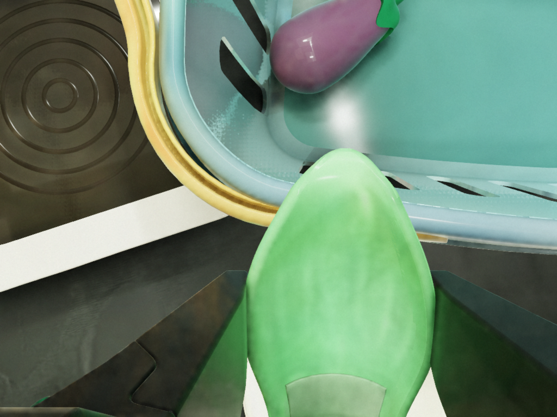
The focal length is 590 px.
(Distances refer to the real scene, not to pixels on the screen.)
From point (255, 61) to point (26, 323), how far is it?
6.75 inches

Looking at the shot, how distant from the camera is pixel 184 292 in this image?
299 mm

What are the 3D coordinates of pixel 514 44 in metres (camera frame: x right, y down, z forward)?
(0.123, -0.086, 0.309)

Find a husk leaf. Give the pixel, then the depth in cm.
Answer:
[373, 357], 11.1 cm

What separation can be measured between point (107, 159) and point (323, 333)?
0.605 feet

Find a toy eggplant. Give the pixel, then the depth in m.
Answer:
[328, 45], 0.269 m

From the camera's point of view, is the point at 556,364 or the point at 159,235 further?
the point at 159,235

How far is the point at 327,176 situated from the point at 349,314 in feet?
0.097

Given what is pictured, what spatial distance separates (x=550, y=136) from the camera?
306mm

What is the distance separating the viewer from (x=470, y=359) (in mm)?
87

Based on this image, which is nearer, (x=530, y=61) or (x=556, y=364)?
(x=556, y=364)

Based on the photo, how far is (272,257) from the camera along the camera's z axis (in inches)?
3.95

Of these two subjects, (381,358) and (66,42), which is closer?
(381,358)

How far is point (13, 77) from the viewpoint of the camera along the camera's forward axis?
27.0cm

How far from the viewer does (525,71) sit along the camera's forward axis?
12.13 inches

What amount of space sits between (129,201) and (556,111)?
8.64 inches

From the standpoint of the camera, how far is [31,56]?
0.271 metres

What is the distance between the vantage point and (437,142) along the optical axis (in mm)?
304

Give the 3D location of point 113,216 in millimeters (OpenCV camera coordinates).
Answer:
(-74, 4, 267)
